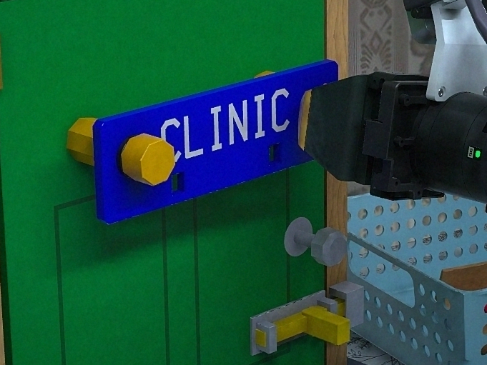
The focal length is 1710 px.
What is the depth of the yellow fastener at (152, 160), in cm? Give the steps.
Actual size ≈ 2.8 cm
Endpoints: (125, 147), (171, 170)
Size in the image = √((171 - 125)² + (170 - 147)²) = 51 px
Distance from the camera = focal length × actual size / size in the image = 1710 × 2.8 / 51 = 93.9 cm
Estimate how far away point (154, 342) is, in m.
1.033
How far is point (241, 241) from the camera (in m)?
1.066
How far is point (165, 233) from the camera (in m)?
1.020
